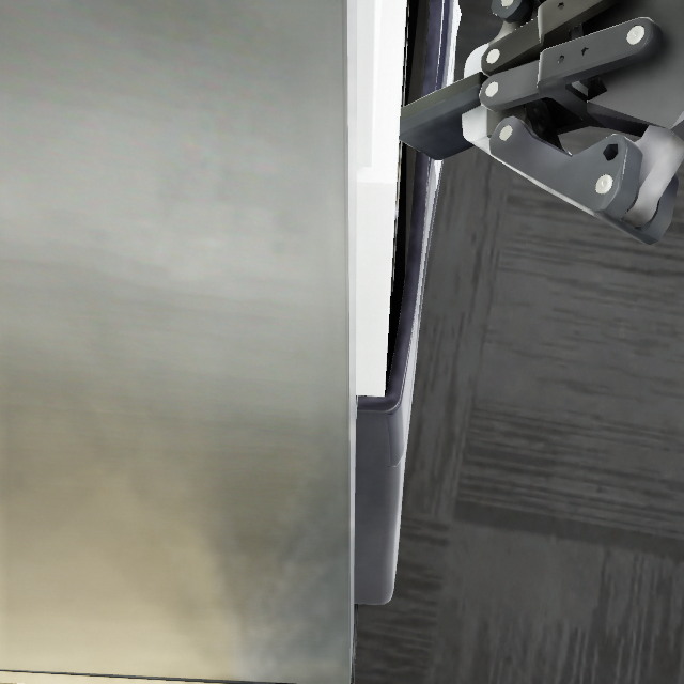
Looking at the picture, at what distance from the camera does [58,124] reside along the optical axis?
12.81 inches

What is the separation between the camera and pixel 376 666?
178.2cm

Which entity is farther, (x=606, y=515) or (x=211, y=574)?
(x=606, y=515)

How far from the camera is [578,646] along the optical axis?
1.783 meters

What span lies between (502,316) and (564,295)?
0.081 metres

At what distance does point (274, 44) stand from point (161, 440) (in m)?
0.233

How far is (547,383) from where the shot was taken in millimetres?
1906

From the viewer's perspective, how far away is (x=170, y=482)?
0.547m

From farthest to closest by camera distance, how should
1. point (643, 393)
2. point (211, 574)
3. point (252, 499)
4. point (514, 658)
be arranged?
1. point (643, 393)
2. point (514, 658)
3. point (211, 574)
4. point (252, 499)

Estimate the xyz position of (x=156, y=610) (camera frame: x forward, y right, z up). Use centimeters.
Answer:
(73.3, -8.5, -12.3)

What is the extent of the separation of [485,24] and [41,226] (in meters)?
1.798

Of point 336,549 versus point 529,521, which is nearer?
point 336,549

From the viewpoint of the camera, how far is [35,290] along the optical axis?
402 mm

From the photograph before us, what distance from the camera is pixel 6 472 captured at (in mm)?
546

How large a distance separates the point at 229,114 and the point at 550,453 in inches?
62.43

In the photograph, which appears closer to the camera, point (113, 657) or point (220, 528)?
point (220, 528)

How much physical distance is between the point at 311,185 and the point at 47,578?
1.264 ft

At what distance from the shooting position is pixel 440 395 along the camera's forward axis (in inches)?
74.96

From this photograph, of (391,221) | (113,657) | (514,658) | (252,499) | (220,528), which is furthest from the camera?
(514,658)

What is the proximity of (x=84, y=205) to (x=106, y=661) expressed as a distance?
537 mm

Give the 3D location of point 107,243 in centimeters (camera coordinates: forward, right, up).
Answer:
(37.5, -5.5, 2.3)

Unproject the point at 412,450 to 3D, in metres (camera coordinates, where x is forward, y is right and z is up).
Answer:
(1.878, 0.082, -0.127)

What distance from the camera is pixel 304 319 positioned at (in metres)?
0.411
